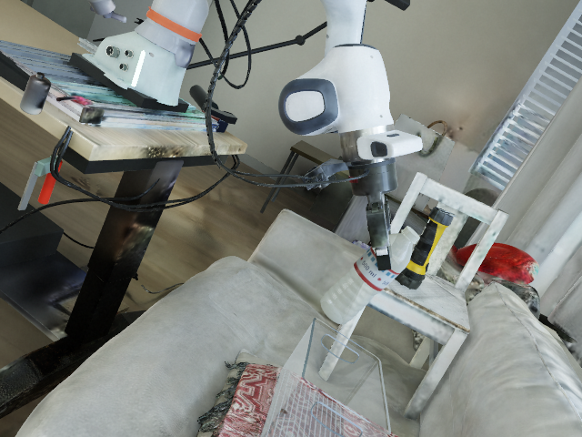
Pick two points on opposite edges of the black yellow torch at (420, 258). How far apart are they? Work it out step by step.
Actual size ≈ 17.0 cm
Opposite edges: (405, 285), (440, 224)
Apparent size = √((440 − 405)² + (285 − 224)²) = 70 px
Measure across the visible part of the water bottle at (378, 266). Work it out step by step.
Actual size ≈ 18.7 cm
Opposite edges: (328, 317), (406, 238)
Apparent size = √((406 − 328)² + (317 − 238)²) = 111 px
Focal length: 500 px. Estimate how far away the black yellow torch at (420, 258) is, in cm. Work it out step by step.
Depth = focal length × actual size / apparent size = 500 × 17.0 / 70 = 121.4 cm
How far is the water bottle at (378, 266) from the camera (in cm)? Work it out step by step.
Depth = focal length × actual size / apparent size = 500 × 18.7 / 111 = 84.2 cm
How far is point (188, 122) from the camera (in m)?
1.17
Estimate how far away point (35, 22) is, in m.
1.40
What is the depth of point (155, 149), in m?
0.98
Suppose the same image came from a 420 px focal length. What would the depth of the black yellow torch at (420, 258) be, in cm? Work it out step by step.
Depth = focal length × actual size / apparent size = 420 × 17.0 / 70 = 102.0 cm
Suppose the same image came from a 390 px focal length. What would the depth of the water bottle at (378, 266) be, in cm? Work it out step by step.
Depth = focal length × actual size / apparent size = 390 × 18.7 / 111 = 65.7 cm
